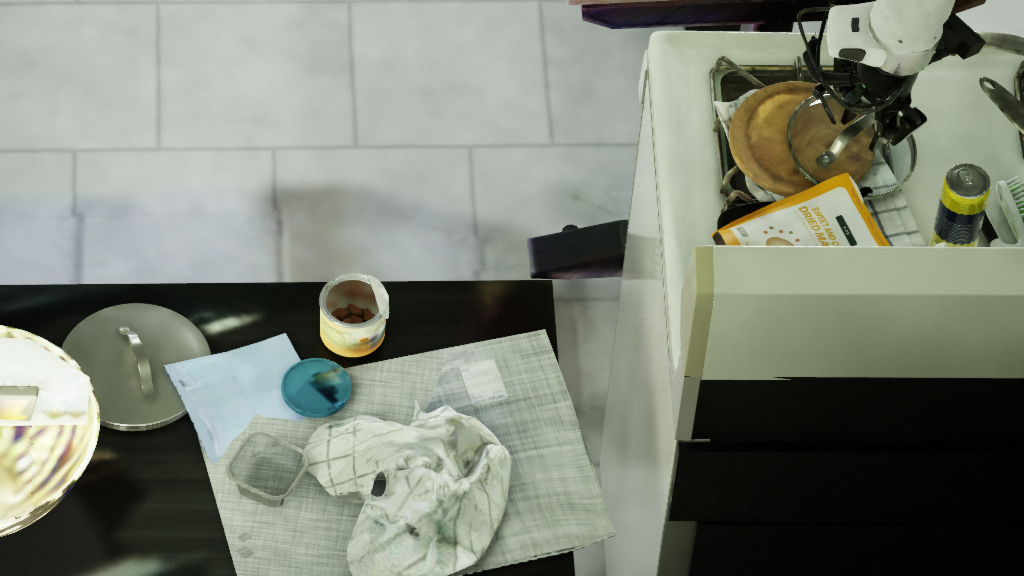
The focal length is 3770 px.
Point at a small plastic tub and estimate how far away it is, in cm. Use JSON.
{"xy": [265, 472], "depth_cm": 457.5}
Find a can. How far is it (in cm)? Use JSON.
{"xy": [967, 209], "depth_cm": 451.3}
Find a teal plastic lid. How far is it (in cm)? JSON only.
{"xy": [332, 383], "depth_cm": 465.7}
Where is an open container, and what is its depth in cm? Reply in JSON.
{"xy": [340, 285], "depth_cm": 469.7}
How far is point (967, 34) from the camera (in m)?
4.514
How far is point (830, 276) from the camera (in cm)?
426.4
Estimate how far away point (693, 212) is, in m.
4.649
